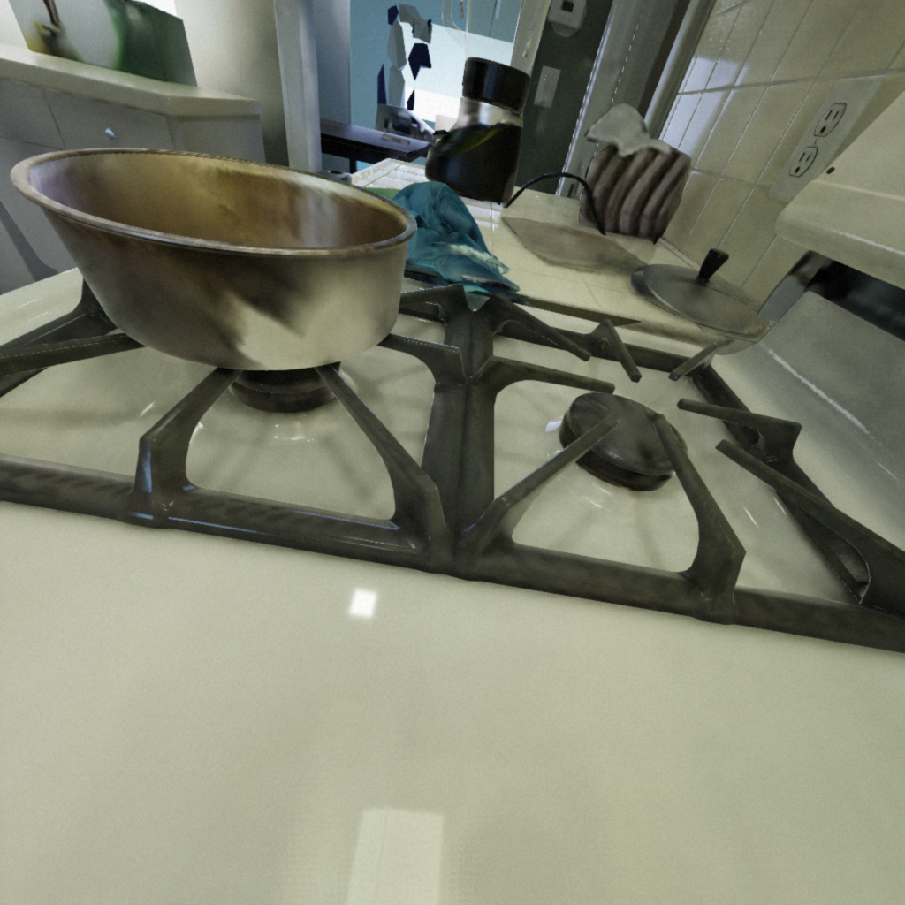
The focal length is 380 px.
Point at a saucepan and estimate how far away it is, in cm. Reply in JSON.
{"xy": [224, 293], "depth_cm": 14.1}
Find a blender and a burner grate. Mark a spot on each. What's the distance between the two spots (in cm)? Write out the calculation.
Blender: pixel (457, 159), depth ≈ 68.4 cm
Burner grate: pixel (726, 604), depth ≈ 15.5 cm
Gap in the image plane ≈ 60.0 cm
Depth gap = 68.4 - 15.5 = 52.9 cm
Straight-line distance = sqrt(gap in the image plane^2 + depth gap^2) = sqrt(60.0^2 + 52.9^2) = 80.0 cm
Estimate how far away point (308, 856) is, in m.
0.089
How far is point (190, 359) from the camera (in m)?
0.162
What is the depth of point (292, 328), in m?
0.160
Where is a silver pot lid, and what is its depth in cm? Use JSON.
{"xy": [703, 293], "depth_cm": 42.7}
